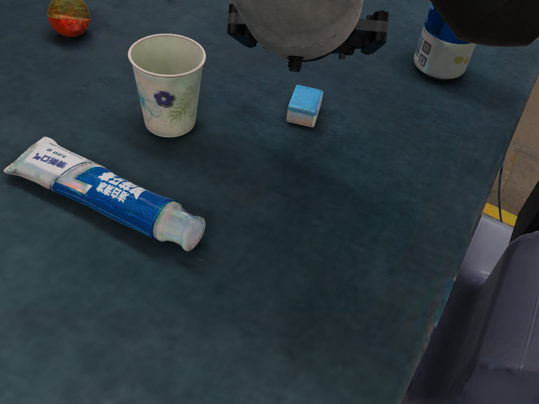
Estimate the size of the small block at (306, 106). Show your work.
True size ≈ 3.3 cm
Endpoints: (289, 102), (319, 109)
Apparent size = √((319 - 289)² + (109 - 102)²) = 31 px
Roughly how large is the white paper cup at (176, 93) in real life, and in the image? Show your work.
True size ≈ 10.1 cm
Endpoints: (161, 33), (186, 133)
Apparent size = √((186 - 161)² + (133 - 33)²) = 103 px
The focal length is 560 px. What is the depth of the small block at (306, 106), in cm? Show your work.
Depth = focal length · true size / apparent size = 560 · 3.3 / 31 = 59.6 cm
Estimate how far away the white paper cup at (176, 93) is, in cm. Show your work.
Depth = focal length · true size / apparent size = 560 · 10.1 / 103 = 54.9 cm
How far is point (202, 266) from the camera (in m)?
0.476
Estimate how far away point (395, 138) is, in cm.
61.6
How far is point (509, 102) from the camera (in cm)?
68.2
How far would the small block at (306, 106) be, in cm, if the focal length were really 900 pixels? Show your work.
Depth = focal length · true size / apparent size = 900 · 3.3 / 31 = 95.8 cm
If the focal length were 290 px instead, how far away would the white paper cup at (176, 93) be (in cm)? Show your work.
Depth = focal length · true size / apparent size = 290 · 10.1 / 103 = 28.4 cm
